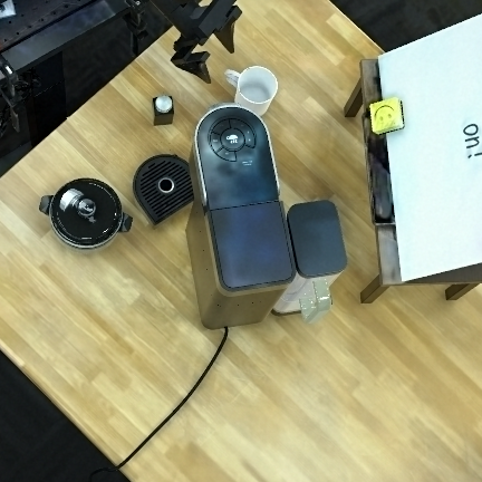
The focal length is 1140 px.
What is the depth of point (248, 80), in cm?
210.0
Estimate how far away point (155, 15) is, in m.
2.952
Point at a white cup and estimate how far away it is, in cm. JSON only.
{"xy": [259, 87], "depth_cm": 211.7}
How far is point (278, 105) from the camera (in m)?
2.128
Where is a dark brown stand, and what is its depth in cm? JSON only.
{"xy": [381, 196], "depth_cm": 188.6}
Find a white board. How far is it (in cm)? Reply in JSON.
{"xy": [481, 68], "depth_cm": 180.2}
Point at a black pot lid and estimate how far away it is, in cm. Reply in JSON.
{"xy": [95, 210], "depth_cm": 195.3}
